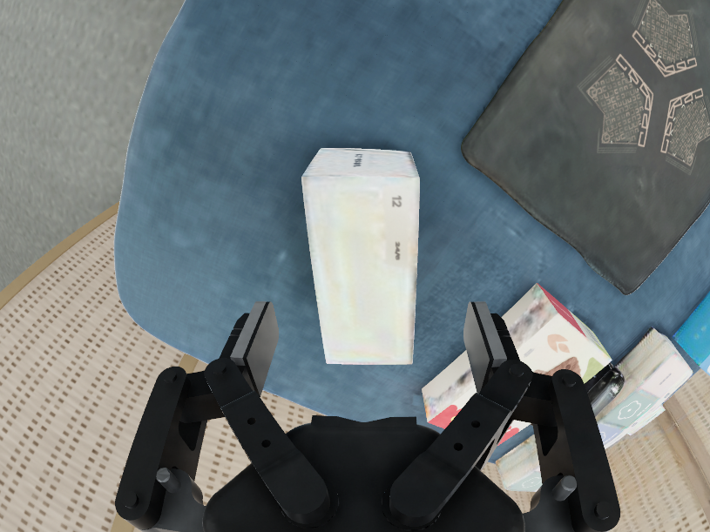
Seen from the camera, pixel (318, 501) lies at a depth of 67 millimetres.
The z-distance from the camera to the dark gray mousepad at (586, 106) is 186 millimetres.
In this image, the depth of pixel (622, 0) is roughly 141 millimetres.
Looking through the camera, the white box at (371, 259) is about 192 millimetres away.
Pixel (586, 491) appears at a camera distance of 65 millimetres.
